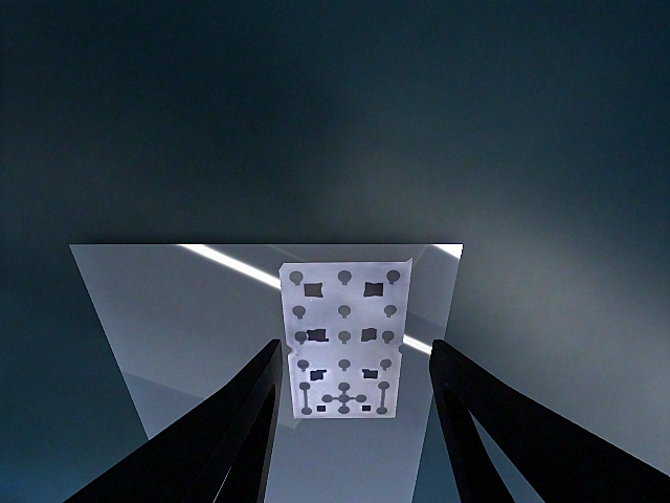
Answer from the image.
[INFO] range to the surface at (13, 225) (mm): 100
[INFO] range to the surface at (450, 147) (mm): 90
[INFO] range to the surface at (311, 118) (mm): 87
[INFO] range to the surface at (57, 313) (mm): 115
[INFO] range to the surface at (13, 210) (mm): 98
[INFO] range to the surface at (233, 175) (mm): 93
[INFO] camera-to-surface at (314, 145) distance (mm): 90
